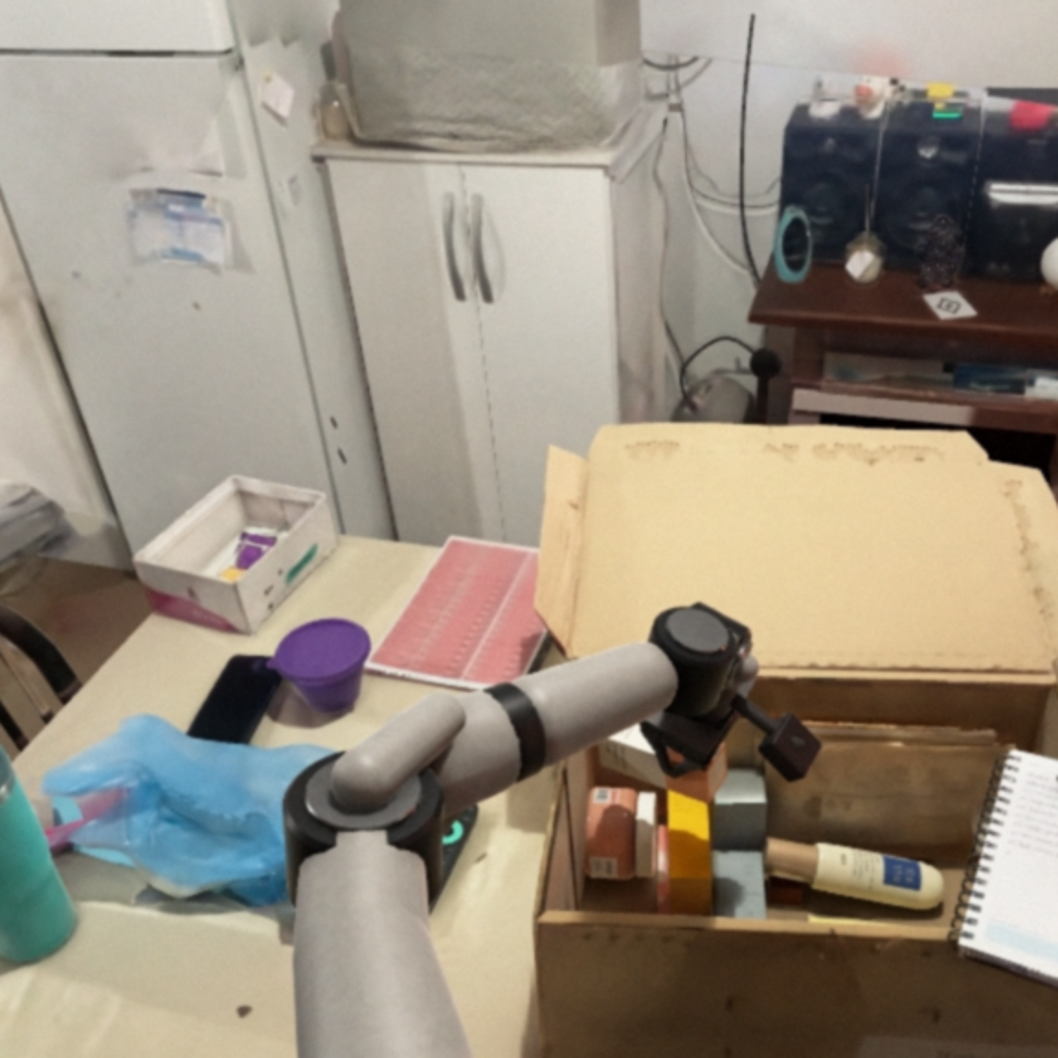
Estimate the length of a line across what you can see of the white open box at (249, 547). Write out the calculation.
Physical size ~ 28.0 cm
Endpoints: (166, 617), (317, 490)
Apparent size = sqrt((317 - 166)**2 + (617 - 490)**2) = 197 px
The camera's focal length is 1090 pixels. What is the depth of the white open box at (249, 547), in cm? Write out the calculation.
Depth = focal length * physical size / apparent size = 1090 * 28.0 / 197 = 154.9 cm
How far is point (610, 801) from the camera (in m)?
1.114
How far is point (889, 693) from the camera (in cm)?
105.2
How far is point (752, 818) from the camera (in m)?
1.089
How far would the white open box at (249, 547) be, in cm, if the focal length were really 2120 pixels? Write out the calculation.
Depth = focal length * physical size / apparent size = 2120 * 28.0 / 197 = 301.3 cm
